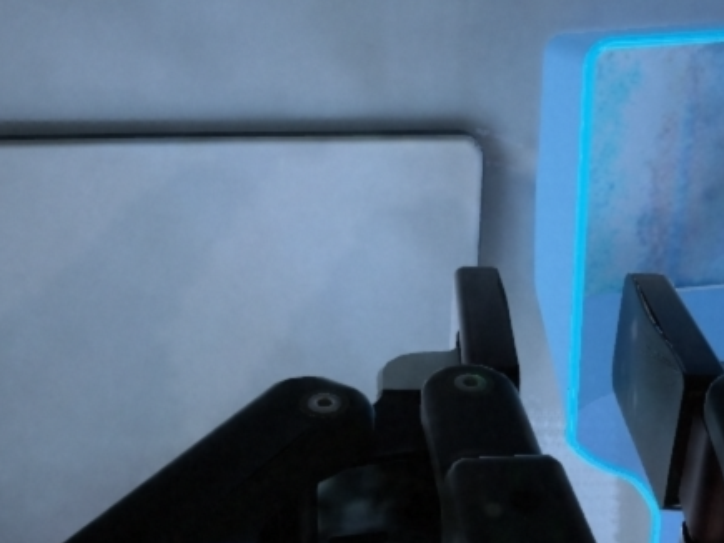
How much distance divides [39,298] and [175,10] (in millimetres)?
63

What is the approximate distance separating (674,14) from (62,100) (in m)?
0.12

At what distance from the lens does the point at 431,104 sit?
19.6cm

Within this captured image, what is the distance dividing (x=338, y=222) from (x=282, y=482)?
3.78 inches

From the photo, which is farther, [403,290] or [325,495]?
[403,290]

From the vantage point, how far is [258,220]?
0.20 metres

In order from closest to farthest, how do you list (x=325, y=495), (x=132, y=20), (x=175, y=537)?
(x=175, y=537) → (x=325, y=495) → (x=132, y=20)

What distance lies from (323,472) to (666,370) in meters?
0.06

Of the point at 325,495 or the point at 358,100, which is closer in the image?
the point at 325,495

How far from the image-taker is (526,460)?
10.5 cm

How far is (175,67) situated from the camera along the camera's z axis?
0.19 m

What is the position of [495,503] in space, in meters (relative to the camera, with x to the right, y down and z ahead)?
(0.013, 0.022, 0.098)

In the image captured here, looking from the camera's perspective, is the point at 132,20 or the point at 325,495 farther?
the point at 132,20

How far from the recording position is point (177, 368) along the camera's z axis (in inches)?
8.35

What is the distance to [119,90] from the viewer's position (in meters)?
0.19

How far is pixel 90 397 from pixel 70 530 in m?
0.04

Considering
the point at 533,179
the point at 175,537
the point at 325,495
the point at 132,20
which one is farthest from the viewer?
the point at 533,179

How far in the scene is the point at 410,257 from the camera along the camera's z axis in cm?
20.5

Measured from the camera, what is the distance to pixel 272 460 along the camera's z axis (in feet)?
0.37

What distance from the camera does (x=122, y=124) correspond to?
193mm

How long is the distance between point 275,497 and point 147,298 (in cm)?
10.3

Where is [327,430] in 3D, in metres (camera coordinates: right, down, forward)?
(-0.004, 0.018, 0.117)

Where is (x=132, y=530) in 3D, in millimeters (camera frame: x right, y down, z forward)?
(-22, 25, 99)
